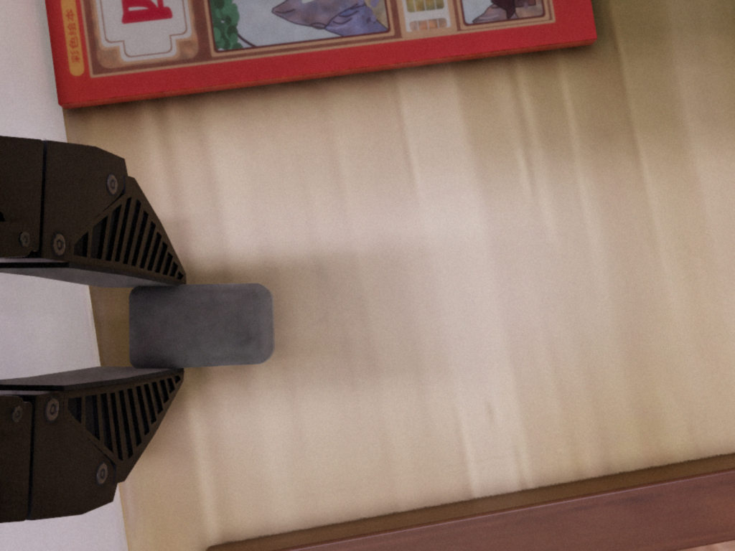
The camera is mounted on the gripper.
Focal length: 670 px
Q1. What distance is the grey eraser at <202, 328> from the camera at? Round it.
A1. That's 20 cm.

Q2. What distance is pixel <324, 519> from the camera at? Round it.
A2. That's 25 cm.

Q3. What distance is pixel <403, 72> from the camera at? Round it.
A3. That's 26 cm.

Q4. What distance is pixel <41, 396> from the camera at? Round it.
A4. That's 13 cm.

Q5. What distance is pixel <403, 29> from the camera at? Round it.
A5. That's 25 cm.

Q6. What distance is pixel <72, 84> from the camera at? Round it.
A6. That's 25 cm.

